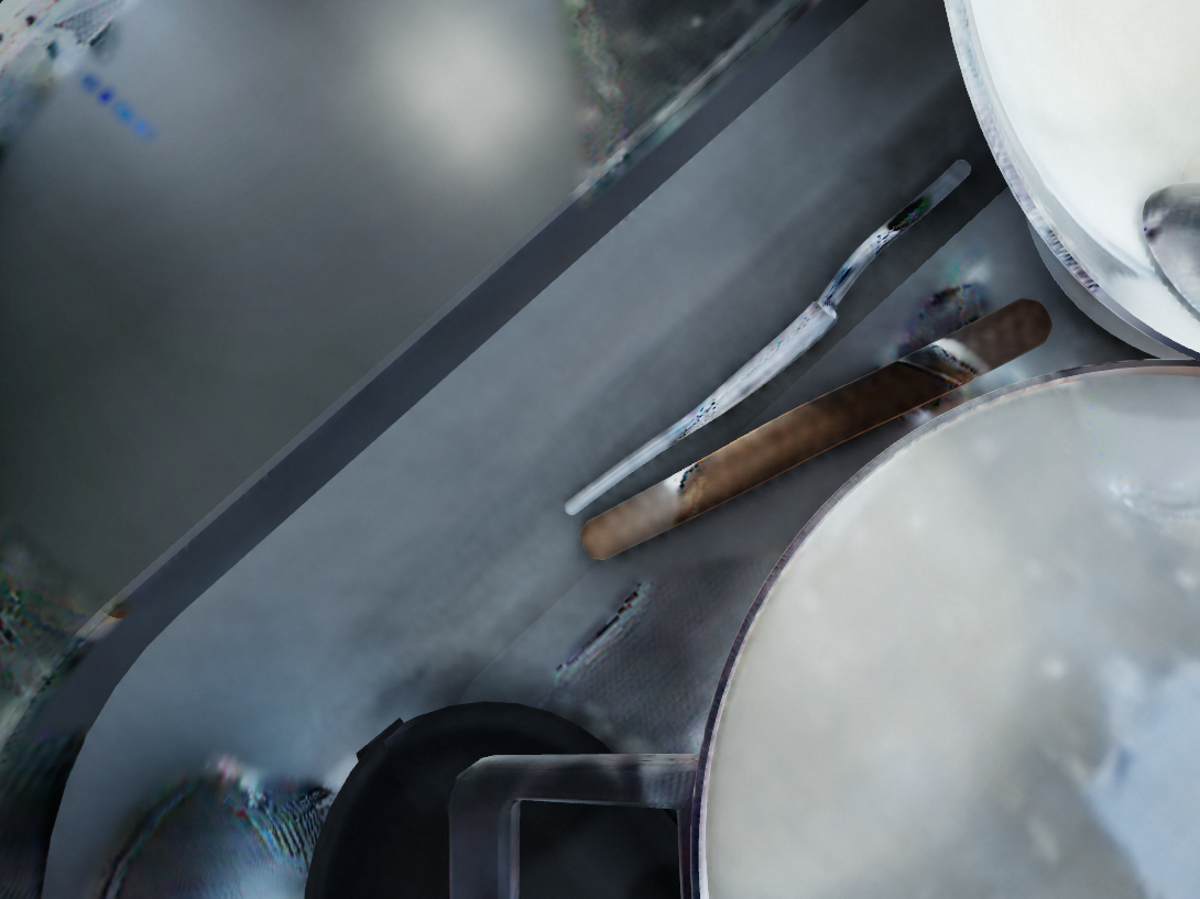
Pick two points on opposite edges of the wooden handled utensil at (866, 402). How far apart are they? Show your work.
Actual size ≈ 16.9 cm
Edges: (582, 542), (1047, 313)
Apparent size = √((1047 - 582)² + (542 - 313)²) = 518 px
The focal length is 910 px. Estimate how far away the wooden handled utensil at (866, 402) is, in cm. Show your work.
Distance = focal length · actual size / apparent size = 910 · 16.9 / 518 = 29.7 cm
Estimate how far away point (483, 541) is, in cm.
29.9
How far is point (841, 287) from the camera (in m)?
0.310
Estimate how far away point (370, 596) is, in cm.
27.6
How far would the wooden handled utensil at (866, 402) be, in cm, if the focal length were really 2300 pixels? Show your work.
Distance = focal length · actual size / apparent size = 2300 · 16.9 / 518 = 75.0 cm
